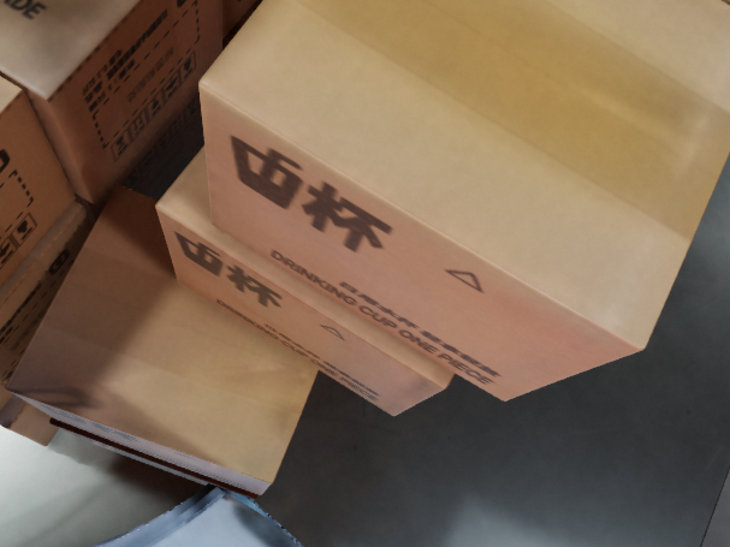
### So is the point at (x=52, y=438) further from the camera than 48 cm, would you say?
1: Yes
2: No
1

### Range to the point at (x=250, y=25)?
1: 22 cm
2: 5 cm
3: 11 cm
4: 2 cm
1

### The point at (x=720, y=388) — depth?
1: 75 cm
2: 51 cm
1

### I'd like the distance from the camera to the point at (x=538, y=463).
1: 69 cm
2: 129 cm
1

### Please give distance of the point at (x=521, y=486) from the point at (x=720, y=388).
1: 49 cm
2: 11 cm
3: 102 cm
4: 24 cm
4

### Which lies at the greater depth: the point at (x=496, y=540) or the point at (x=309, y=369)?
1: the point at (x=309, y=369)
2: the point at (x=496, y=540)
2

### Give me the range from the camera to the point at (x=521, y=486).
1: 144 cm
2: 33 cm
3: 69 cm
3

